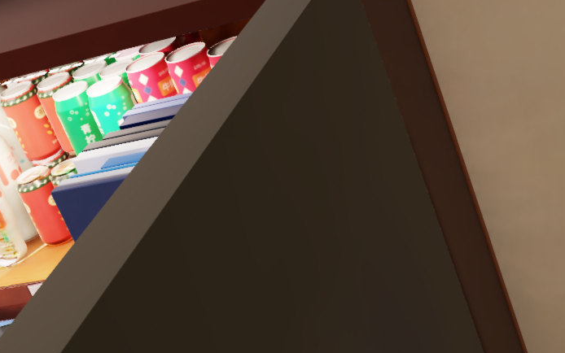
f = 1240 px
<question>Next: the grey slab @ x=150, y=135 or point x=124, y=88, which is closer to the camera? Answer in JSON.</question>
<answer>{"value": "grey slab @ x=150, y=135"}</answer>
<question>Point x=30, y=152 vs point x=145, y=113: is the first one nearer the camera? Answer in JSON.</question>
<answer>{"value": false}</answer>
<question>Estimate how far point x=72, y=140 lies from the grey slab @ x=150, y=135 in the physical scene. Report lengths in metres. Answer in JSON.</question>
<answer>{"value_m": 0.38}</answer>
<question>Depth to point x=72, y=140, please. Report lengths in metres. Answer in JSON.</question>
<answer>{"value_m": 1.85}</answer>
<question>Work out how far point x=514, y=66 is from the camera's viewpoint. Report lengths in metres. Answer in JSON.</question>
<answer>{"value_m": 1.93}</answer>
